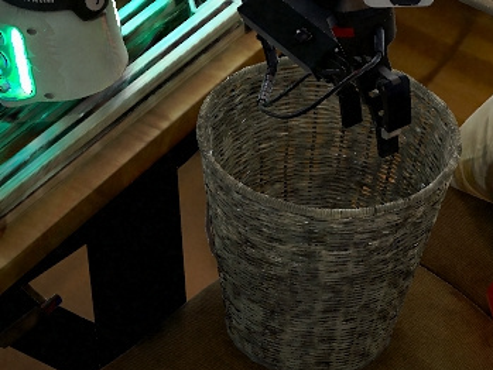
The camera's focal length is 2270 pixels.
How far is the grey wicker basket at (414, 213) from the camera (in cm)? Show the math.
Physical span ~ 23.8 cm
Edge pixels: (209, 212), (430, 232)
Apparent span = sqrt((430 - 209)**2 + (232 - 212)**2) = 222 px
Depth = focal length * physical span / apparent span = 2270 * 23.8 / 222 = 243.4 cm
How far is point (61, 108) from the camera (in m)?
2.47
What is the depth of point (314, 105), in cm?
209.7
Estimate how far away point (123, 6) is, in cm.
263.6
